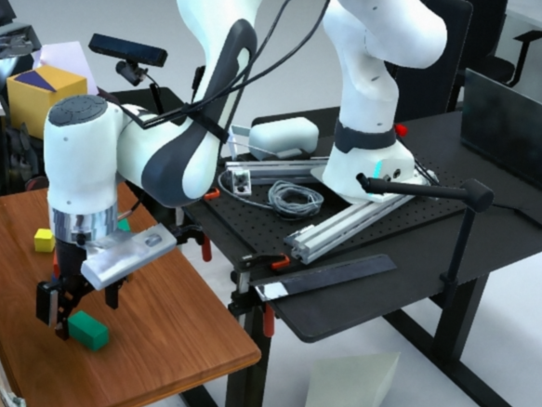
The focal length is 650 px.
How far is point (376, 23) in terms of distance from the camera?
1128 millimetres

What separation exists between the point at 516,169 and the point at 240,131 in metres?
0.703

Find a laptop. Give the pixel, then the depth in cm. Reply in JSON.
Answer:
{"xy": [513, 140], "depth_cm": 159.5}

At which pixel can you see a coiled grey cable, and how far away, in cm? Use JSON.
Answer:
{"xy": [300, 209], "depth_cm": 130.5}

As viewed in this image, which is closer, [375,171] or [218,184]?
[375,171]

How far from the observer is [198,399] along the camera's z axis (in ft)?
5.960

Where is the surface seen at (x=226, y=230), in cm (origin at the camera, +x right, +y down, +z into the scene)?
(-8.9, 5.5, 129.0)

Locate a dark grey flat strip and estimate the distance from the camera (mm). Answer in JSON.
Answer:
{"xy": [300, 279], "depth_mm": 1159}

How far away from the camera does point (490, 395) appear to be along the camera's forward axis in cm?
194.2

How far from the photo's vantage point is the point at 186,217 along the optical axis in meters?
2.568

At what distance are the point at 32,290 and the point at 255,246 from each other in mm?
402

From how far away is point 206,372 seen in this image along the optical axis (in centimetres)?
95.7

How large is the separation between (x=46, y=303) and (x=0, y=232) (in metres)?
0.383

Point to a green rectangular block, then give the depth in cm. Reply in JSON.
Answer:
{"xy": [85, 333], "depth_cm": 95.4}

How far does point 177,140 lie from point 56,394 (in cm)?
39.1

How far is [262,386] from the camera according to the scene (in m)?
1.522

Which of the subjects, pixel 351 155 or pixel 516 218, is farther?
pixel 516 218

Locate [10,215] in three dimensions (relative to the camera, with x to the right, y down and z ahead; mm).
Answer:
(-494, 22, 1240)

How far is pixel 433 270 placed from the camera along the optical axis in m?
1.244

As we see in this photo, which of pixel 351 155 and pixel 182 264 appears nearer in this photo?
pixel 182 264

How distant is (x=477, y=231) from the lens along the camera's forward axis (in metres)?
1.381
